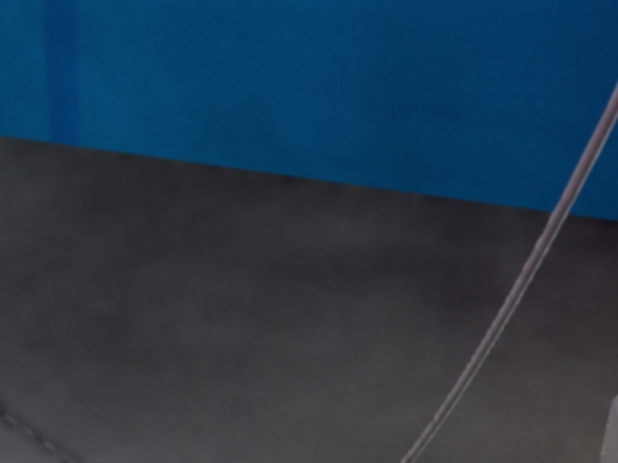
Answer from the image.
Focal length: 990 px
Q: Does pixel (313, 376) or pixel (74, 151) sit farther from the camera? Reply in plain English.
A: Pixel (74, 151) is further away.
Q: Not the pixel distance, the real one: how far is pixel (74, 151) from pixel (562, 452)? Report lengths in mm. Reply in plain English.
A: Approximately 656 mm.
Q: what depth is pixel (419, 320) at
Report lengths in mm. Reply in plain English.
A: Close to 1071 mm.
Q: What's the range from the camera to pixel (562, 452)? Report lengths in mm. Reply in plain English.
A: It's 981 mm away.
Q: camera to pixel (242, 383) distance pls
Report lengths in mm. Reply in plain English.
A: Approximately 1008 mm.
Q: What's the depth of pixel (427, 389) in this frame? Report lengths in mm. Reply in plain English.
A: About 1017 mm.
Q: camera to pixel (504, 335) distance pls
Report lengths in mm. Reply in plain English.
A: Roughly 1066 mm.
